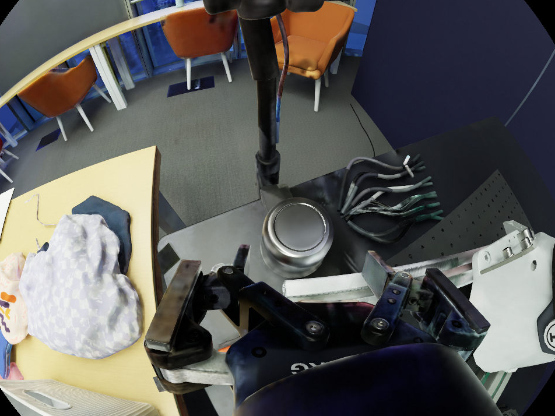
[INFO] d(the purple patterned cloth at (x=65, y=291), point (x=339, y=120)): 69 in.
[INFO] d(point (x=427, y=163), the chair at (x=55, y=76)): 83 in.
[INFO] d(point (x=143, y=284), the steel cup at (x=297, y=229)): 11 in.
[INFO] d(point (x=350, y=347), point (x=141, y=302)): 14 in.
[INFO] d(point (x=160, y=354), point (x=347, y=115)): 73 in.
[INFO] farther target (point (x=141, y=302), the purple patterned cloth at (x=65, y=291)): Point (x=141, y=302).
[INFO] how much farther the chair at (x=55, y=76) is than point (x=160, y=354): 31 in.
